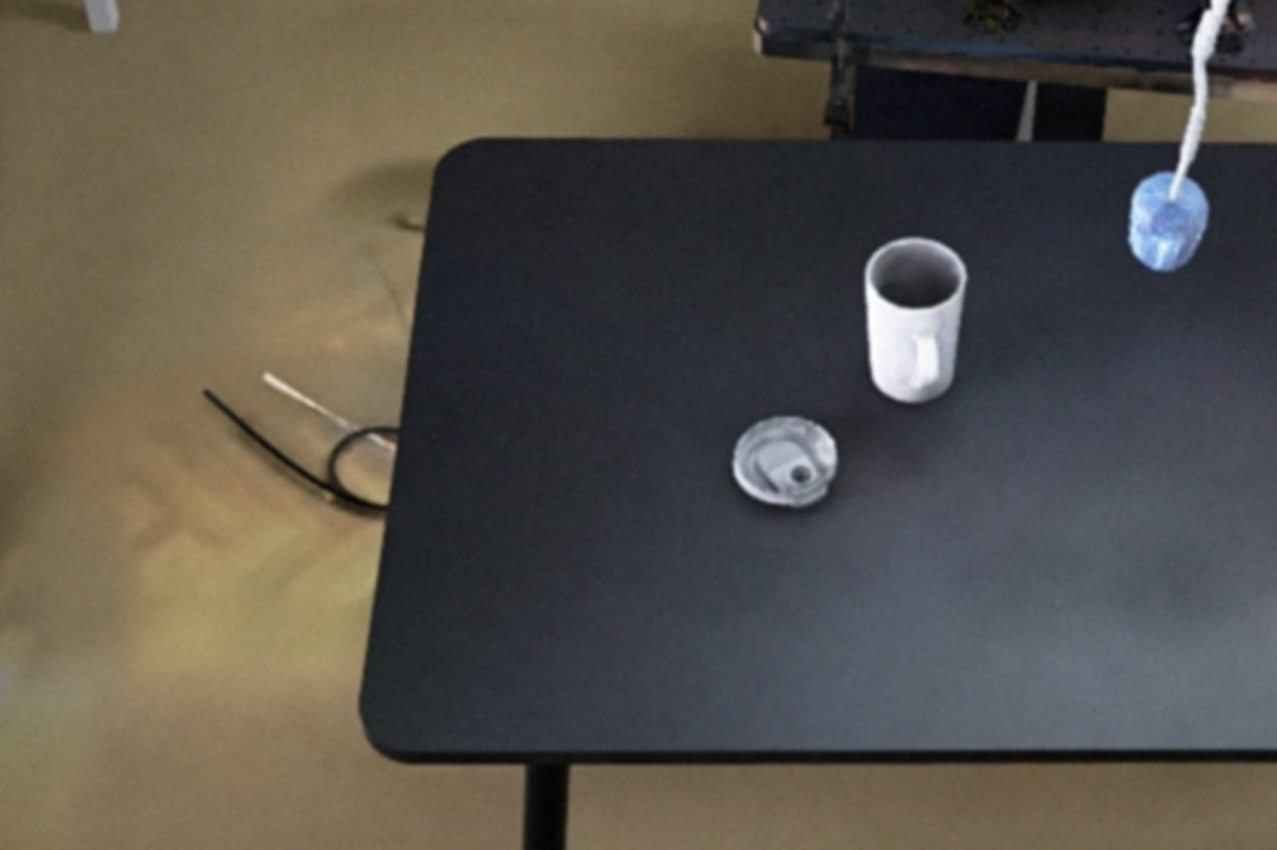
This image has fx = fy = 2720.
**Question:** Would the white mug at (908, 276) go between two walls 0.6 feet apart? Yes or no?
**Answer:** Yes

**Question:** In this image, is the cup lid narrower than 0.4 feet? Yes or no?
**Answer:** Yes

